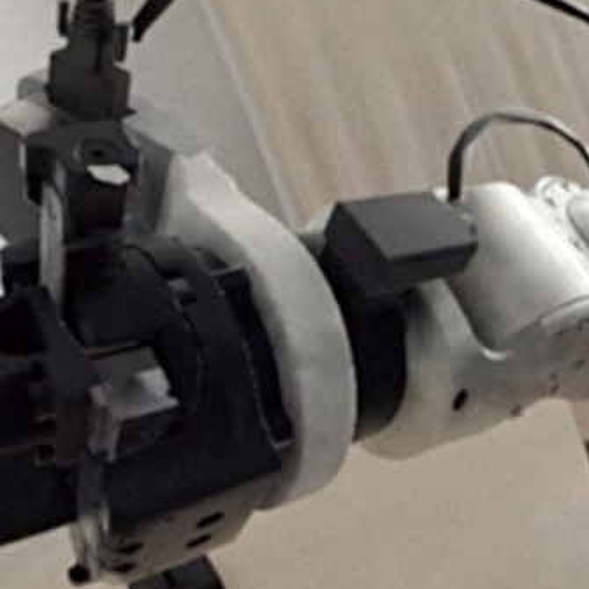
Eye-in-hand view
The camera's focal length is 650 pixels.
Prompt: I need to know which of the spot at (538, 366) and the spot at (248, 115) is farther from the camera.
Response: The spot at (248, 115)

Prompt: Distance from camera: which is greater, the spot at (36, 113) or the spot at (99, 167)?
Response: The spot at (36, 113)

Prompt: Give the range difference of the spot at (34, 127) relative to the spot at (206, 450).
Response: 3.9 cm

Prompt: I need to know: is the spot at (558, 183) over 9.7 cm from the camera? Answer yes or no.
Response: Yes

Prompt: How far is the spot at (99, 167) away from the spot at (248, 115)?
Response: 168.1 cm

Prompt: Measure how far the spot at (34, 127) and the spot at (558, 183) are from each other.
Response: 14.8 cm

